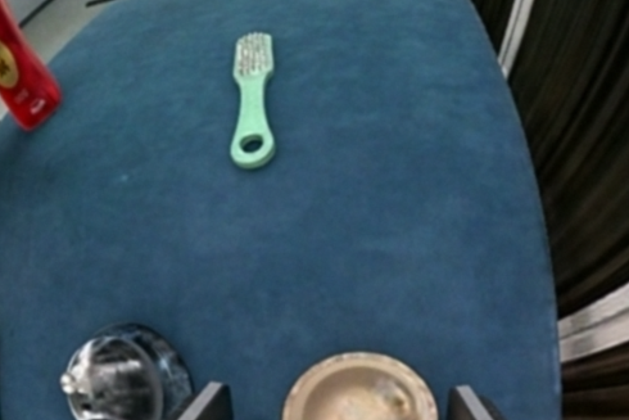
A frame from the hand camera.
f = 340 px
[request] Within 0.04 m, is the end effector aimed at pixel (232,344)?
[reply] No.
[request] Estimate the sideways and vertical offset of the green foot file brush at (261,70) from the gripper's line of sight. Answer in meters. No need to be exact.
[reply] left: 0.07, up: 0.20
[request] left or right of the gripper, pixel (433,144)?
[reply] right
[request] If the end effector travels 0.3 m straight along where it's pointed, does it stop short of the green foot file brush at (261,70)?
[reply] No.
